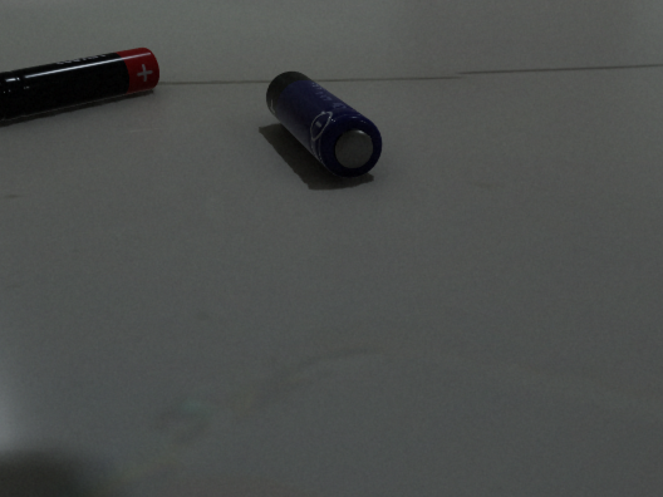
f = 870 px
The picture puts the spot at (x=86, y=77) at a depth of 7.6 inches.
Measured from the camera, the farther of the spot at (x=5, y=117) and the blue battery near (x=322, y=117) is the spot at (x=5, y=117).
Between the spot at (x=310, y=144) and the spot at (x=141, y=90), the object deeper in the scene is the spot at (x=141, y=90).
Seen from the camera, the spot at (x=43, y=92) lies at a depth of 7.4 inches.
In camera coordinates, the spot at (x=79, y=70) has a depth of 7.6 inches.
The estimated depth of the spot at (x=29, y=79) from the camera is 7.3 inches.
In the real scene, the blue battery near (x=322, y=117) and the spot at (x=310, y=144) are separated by 0.2 inches, point to point.
